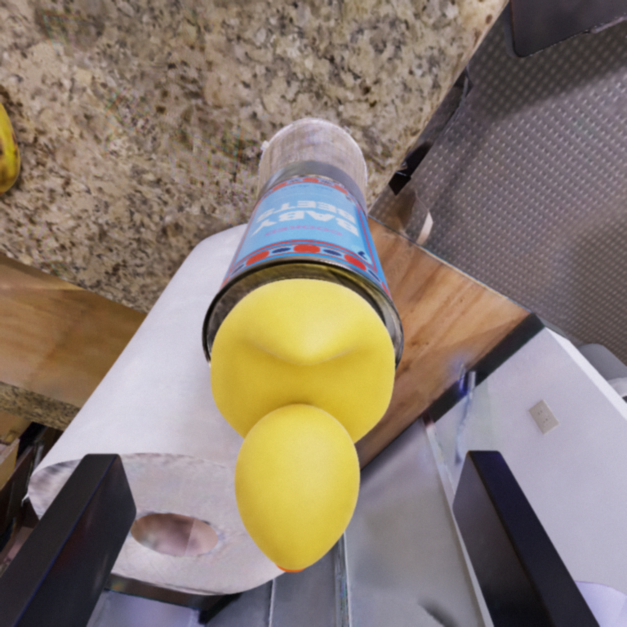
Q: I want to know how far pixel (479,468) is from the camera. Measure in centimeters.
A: 7.8cm
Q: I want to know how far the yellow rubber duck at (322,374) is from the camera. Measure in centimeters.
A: 10.7cm
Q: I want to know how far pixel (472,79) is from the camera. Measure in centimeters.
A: 111.8cm
